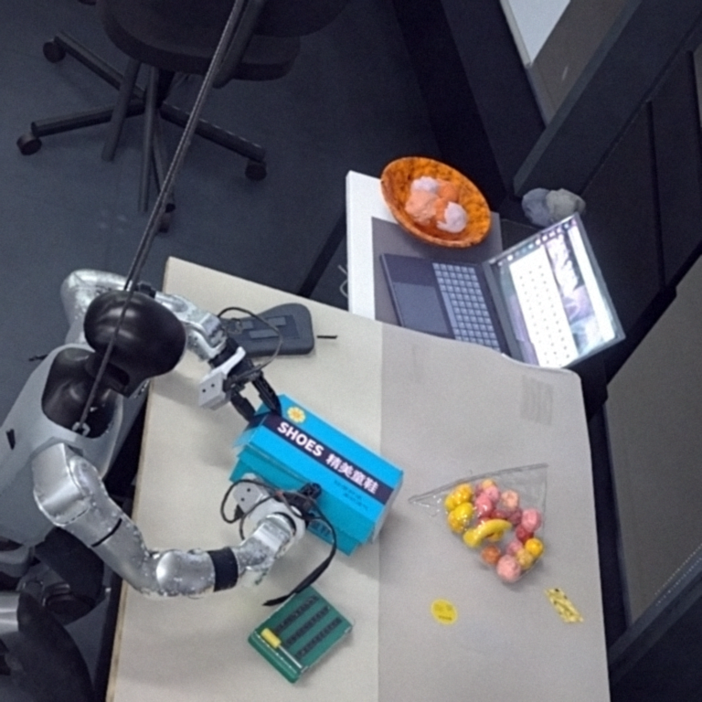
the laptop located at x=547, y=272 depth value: 3.6 meters.
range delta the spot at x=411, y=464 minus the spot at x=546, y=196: -0.8 meters.
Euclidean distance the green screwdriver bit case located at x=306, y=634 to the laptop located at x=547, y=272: 1.2 meters.
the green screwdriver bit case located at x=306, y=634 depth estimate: 2.7 meters.
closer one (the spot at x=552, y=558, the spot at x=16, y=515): The spot at x=16, y=515.
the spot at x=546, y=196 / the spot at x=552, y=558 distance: 1.1 meters.
